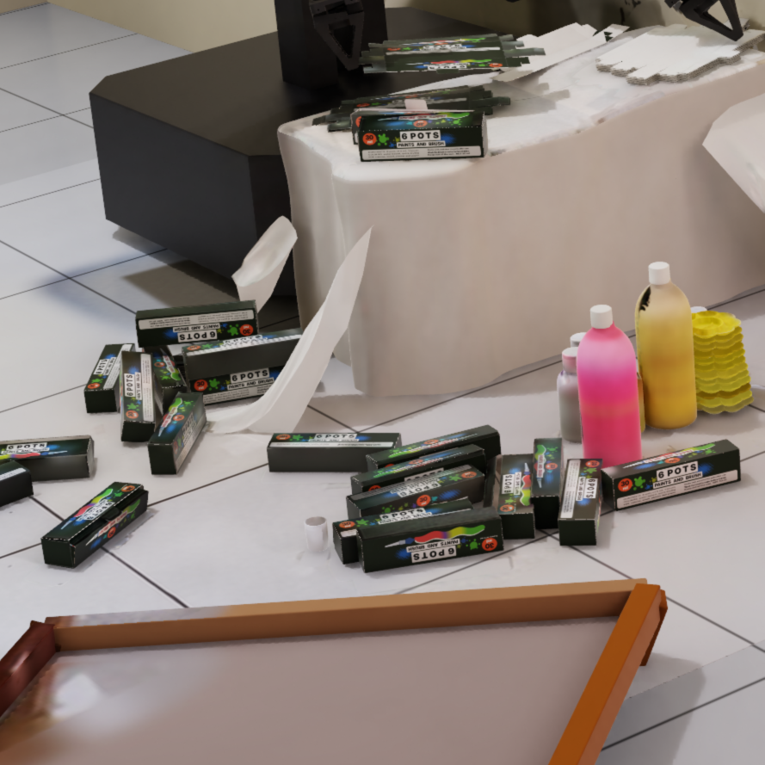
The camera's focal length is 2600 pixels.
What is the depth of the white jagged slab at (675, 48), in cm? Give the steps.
Real size: about 21.6 cm
Opposite edges: (602, 59), (757, 37)
Size in pixels = sqrt((757 - 602)^2 + (59 - 37)^2) = 157 px
Distance = focal length * real size / size in pixels = 2600 * 21.6 / 157 = 357.7 cm
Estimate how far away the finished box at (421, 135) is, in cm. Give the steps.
Real size: about 16.6 cm
Opposite edges: (357, 138), (486, 133)
Size in pixels = sqrt((486 - 357)^2 + (138 - 133)^2) = 129 px
Distance = focal length * real size / size in pixels = 2600 * 16.6 / 129 = 334.6 cm
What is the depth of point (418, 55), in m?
3.48
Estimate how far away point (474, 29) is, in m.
4.11
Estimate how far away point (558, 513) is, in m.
2.92
